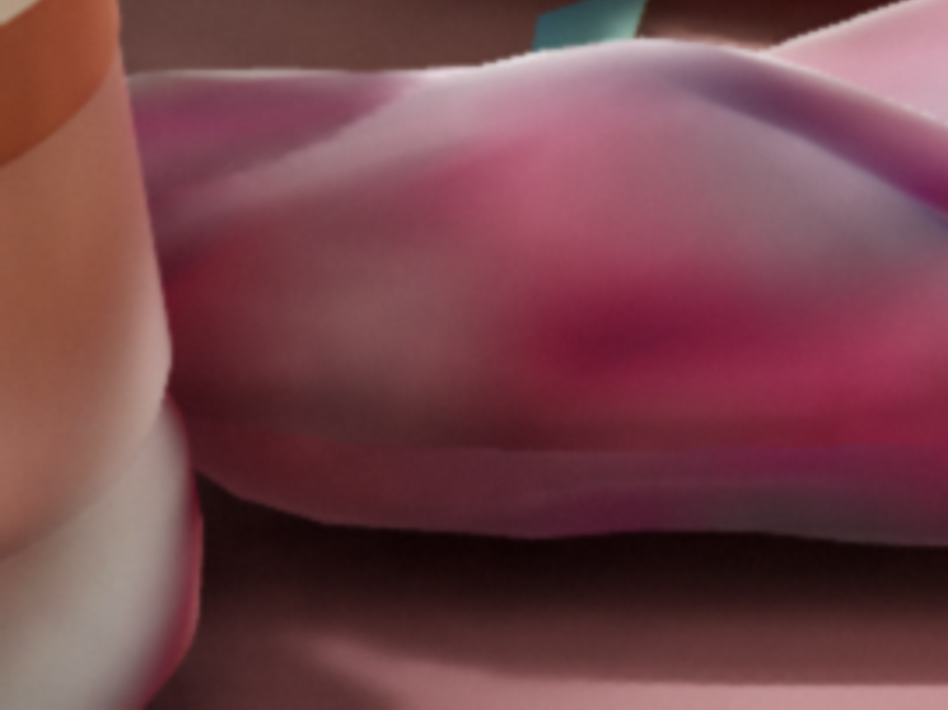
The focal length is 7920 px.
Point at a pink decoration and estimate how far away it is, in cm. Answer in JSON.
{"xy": [449, 313], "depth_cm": 49.0}
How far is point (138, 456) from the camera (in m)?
0.478
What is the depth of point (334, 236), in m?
0.495
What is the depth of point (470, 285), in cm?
49.0
